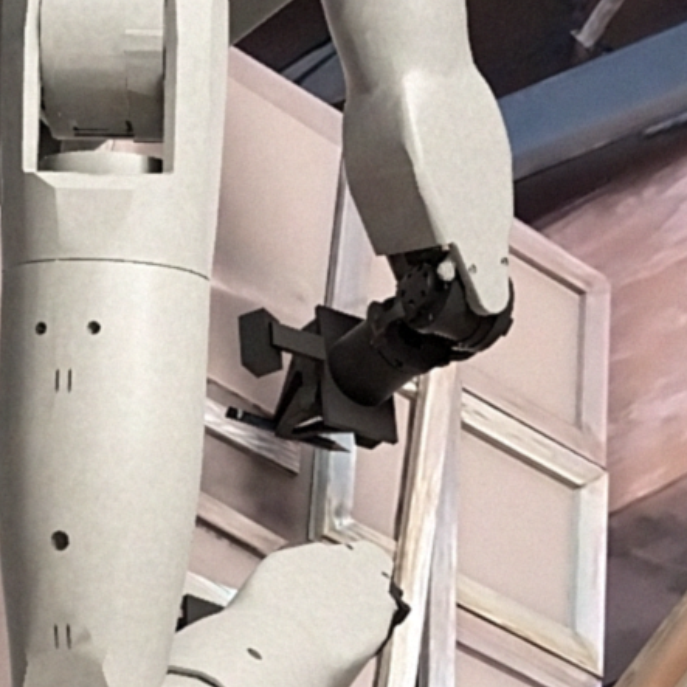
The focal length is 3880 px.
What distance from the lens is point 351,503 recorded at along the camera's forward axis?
121.33 inches

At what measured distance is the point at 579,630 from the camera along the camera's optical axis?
3.20 metres

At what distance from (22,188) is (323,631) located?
0.41 metres

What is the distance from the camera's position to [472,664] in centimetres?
311.2

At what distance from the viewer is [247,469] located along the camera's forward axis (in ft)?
9.99

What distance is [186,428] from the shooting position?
6.842ft

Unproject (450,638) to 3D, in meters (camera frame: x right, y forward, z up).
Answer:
(0.085, 3.077, -0.234)

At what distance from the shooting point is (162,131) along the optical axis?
6.978ft

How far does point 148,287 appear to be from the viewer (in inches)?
81.73

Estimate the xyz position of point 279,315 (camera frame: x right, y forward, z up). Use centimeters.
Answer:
(-5.1, 314.3, 2.3)

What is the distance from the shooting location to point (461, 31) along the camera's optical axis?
9.219 feet

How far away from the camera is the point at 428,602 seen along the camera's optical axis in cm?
308.2

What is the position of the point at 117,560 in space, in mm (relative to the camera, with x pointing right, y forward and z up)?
(-120, 2055, -115)

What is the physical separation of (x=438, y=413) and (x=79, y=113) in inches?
43.09

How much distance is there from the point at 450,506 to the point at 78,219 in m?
1.11

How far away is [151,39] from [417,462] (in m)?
1.09
